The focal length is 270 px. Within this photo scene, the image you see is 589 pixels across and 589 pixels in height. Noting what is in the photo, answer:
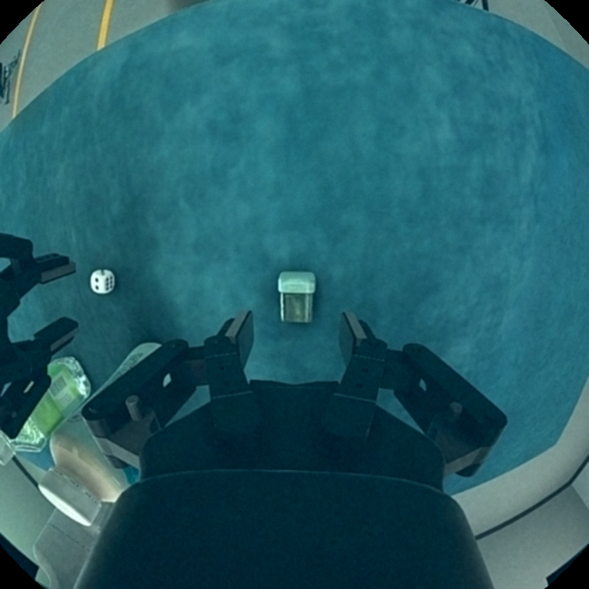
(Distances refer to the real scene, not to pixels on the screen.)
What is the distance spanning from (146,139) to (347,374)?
22.8 cm

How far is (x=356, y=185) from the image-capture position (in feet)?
0.60

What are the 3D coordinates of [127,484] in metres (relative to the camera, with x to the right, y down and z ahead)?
(-0.103, 0.117, 0.112)

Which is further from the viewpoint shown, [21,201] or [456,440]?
[21,201]

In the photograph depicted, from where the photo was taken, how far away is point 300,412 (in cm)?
7.3

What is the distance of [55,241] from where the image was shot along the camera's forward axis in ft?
0.65

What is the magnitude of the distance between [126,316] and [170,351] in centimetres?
16.2

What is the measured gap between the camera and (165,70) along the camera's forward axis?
0.15m

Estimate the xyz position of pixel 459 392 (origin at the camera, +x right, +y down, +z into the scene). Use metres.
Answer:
(0.056, 0.033, 0.075)

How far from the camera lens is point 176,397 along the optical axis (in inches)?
3.98

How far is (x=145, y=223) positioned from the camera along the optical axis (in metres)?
0.19

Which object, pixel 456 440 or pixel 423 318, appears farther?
pixel 423 318

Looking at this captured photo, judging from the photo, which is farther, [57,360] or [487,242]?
[57,360]

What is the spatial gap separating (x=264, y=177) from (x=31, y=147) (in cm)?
29.3

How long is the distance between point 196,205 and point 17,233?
0.27 m

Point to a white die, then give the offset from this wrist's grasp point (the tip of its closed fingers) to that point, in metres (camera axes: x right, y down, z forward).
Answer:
[99, 280], offset (-0.173, -0.033, 0.037)

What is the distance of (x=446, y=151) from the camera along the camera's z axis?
171mm

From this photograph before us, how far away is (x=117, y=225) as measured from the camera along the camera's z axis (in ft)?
0.64
